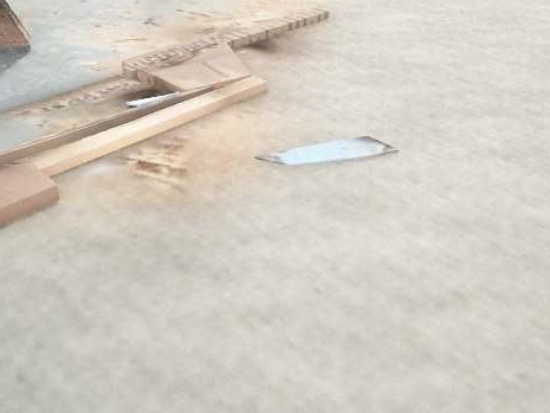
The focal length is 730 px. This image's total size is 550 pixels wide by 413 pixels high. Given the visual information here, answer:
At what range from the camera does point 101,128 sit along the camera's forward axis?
27.62 inches

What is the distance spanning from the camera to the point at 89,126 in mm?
693

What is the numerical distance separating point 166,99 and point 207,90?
5.2 centimetres

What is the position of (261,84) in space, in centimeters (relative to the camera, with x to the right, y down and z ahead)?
(-1.4, -13.6, 80.5)

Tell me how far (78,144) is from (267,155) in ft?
0.57

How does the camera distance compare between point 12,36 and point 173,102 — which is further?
point 12,36

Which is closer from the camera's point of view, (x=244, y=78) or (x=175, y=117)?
(x=175, y=117)

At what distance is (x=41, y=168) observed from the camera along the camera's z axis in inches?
25.49

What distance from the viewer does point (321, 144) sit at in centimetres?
69.9

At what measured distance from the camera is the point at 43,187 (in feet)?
2.01

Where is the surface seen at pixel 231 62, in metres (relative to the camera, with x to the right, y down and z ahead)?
(-0.052, -0.172, 0.862)

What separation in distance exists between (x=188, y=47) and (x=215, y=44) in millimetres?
35

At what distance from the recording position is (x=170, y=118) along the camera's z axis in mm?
730

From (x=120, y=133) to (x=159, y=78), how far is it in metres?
0.14

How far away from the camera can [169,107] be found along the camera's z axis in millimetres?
753

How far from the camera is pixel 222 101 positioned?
30.39 inches
